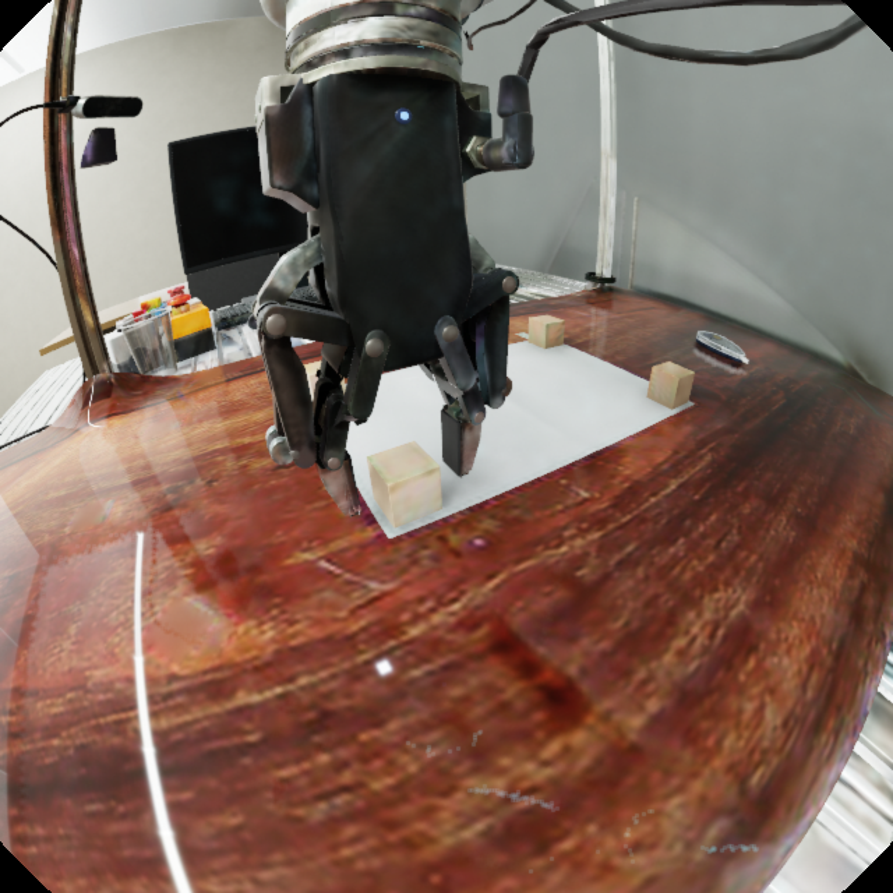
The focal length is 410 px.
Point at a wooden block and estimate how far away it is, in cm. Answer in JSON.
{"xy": [405, 484], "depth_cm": 20.4}
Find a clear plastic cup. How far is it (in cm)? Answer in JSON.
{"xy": [154, 339], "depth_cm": 40.1}
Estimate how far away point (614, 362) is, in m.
0.410
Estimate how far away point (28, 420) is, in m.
0.388
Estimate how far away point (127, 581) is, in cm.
17.5
